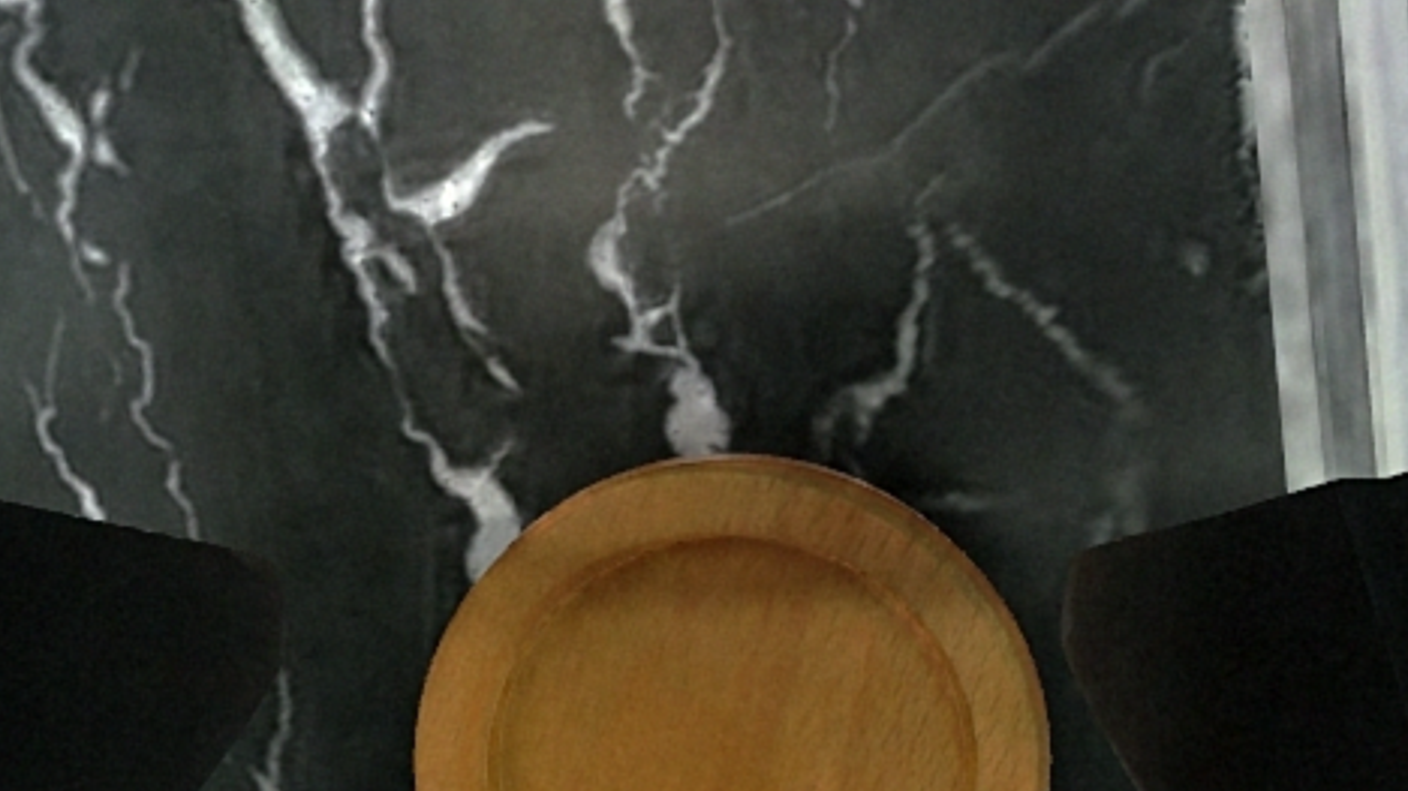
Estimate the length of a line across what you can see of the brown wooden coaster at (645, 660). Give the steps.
Actual span ≈ 8.8 cm
Opposite edges: (418, 708), (1046, 708)
Span in the image = 1046 − 418 = 628 px
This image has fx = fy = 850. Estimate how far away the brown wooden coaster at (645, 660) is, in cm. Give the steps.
Distance = focal length × actual span / span in the image = 850 × 8.8 / 628 = 11.9 cm
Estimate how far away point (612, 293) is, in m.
0.120
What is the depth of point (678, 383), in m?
0.121
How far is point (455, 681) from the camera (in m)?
0.118
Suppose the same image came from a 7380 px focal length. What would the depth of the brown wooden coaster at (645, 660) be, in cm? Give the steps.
Distance = focal length × actual span / span in the image = 7380 × 8.8 / 628 = 103.4 cm
